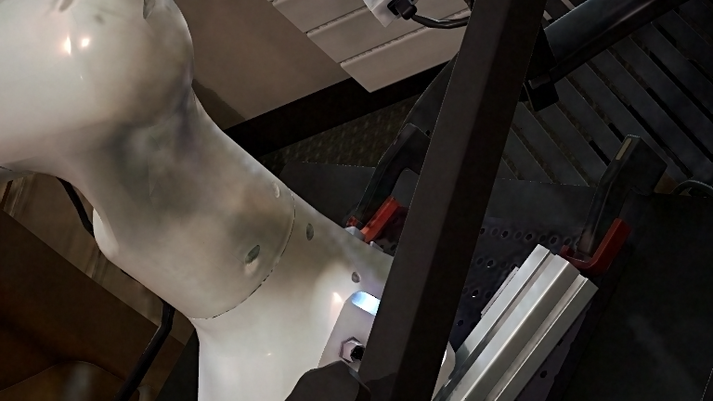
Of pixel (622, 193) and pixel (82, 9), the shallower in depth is pixel (82, 9).
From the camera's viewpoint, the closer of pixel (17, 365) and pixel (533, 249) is pixel (533, 249).
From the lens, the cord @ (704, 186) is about 124cm away.
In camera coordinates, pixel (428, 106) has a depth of 198cm.
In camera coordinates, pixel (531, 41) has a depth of 68cm.
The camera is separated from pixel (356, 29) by 256cm.
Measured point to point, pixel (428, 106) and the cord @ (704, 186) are 77cm apart.
